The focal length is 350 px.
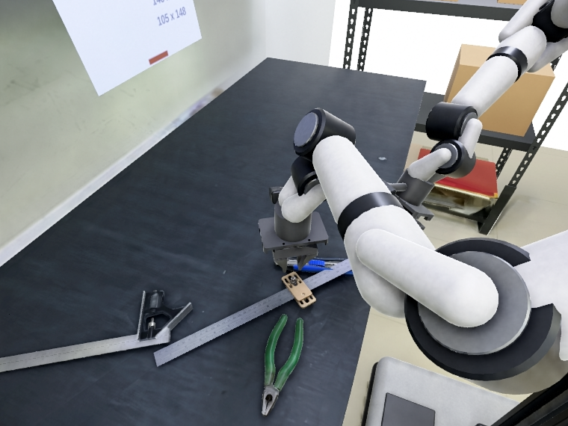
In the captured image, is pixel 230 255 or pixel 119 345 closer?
pixel 119 345

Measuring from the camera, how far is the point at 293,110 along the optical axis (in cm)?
120.4

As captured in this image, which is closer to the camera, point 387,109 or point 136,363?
point 136,363

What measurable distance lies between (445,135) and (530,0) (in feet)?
0.971

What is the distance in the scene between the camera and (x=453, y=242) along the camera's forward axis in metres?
0.237

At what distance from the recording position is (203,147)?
103.1cm

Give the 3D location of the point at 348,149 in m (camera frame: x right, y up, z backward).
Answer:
(0.071, 0.069, -0.379)

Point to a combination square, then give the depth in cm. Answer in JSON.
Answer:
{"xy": [47, 356], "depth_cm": 56.2}

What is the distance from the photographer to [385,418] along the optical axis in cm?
104.2

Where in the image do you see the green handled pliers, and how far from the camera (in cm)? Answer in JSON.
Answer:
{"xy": [299, 332], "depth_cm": 58.2}

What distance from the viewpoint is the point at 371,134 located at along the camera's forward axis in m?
1.089

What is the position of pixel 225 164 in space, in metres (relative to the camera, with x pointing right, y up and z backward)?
(-0.163, 0.134, -0.966)

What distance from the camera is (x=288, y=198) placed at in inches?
19.49

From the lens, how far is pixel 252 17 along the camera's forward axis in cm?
144.2

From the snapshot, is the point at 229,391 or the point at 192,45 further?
the point at 192,45

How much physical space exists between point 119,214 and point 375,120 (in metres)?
0.831

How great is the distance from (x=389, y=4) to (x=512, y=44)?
0.970 meters

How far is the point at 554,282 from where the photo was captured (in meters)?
0.185

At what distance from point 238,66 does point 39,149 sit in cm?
91.0
